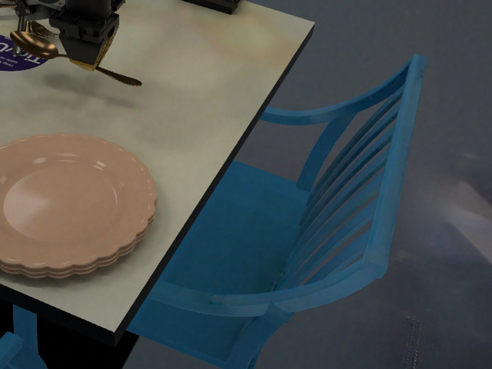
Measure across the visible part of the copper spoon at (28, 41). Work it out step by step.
True span ≈ 7.5 cm
Opposite edges: (10, 33), (57, 56)
Span in the image = √((57 - 10)² + (56 - 33)²) = 52 px
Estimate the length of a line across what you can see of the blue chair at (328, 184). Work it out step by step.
True span ≈ 61.3 cm
Opposite edges: (214, 365), (407, 60)
Span in the image = √((407 - 214)² + (365 - 60)²) = 361 px
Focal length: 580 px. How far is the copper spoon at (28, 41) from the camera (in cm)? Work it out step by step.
Distance from the camera = focal length × true span / span in the image = 580 × 7.5 / 52 = 83.7 cm
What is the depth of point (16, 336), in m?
0.741
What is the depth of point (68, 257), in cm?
61.2
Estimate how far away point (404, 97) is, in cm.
89.8
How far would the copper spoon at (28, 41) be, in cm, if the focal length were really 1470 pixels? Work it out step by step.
Distance from the camera = focal length × true span / span in the image = 1470 × 7.5 / 52 = 212.0 cm
